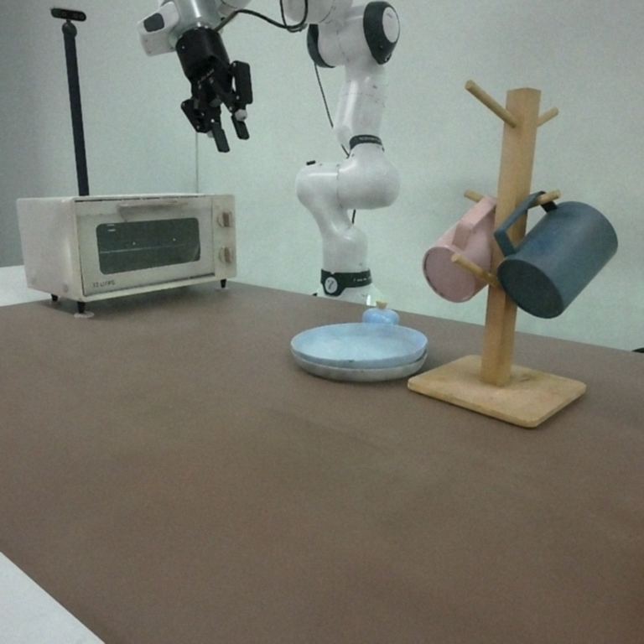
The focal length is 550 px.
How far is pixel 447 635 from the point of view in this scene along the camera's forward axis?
30.1 cm

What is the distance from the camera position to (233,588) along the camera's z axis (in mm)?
331

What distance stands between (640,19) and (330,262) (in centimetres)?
84.9

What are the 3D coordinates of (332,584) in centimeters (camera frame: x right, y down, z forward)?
(0.6, 16.1, 33.7)

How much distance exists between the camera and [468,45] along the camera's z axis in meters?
1.412

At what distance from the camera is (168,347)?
79.8cm

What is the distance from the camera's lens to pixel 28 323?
91.0cm

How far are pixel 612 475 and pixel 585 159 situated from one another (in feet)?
3.434

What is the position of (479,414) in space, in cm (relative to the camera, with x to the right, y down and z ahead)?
(16.9, 10.0, 59.0)

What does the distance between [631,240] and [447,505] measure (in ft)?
3.630

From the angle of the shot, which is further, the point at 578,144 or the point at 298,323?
the point at 578,144

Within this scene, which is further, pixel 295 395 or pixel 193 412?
pixel 295 395

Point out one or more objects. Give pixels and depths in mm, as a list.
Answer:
- teal mug (542, 285): 551 mm
- toaster oven (73, 253): 916 mm
- light blue plate (355, 353): 737 mm
- light grey plate (345, 375): 666 mm
- wooden mug rack (506, 397): 611 mm

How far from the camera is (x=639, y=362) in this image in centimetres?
77.9

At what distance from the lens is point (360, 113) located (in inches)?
48.11

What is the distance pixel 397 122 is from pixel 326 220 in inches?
20.17

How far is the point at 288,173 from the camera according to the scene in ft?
6.030

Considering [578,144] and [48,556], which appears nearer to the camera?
[48,556]
